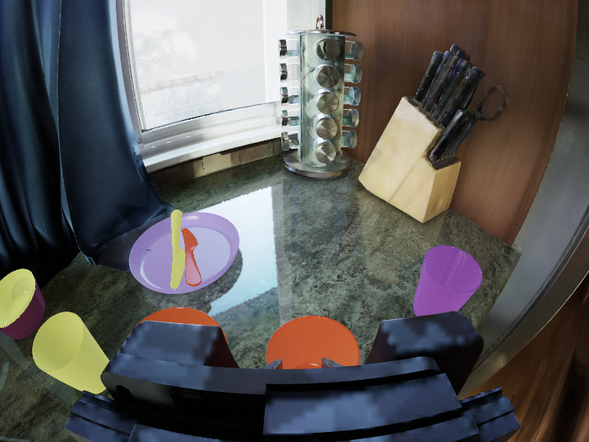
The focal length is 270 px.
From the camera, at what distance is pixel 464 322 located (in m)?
0.045

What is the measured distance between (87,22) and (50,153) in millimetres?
231

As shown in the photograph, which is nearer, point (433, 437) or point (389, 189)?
point (433, 437)

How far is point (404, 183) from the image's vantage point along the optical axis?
0.486 meters

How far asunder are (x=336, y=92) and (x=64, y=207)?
618 millimetres

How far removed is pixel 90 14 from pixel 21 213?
1.231ft

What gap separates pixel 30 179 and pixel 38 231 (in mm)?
117

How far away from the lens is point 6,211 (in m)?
0.321

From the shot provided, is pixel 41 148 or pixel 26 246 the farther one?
pixel 26 246

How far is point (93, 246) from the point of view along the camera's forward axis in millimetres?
386

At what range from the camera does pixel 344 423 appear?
0.097 feet

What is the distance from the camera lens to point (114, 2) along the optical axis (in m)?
0.290

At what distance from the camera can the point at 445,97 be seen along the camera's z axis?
0.354 m

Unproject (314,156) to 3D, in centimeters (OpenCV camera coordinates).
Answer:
(4.6, -15.1, 63.5)

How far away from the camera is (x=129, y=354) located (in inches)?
1.57

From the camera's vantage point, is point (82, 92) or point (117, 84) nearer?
point (82, 92)

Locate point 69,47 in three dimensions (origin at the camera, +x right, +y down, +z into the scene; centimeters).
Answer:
(-36.1, -27.8, 26.9)
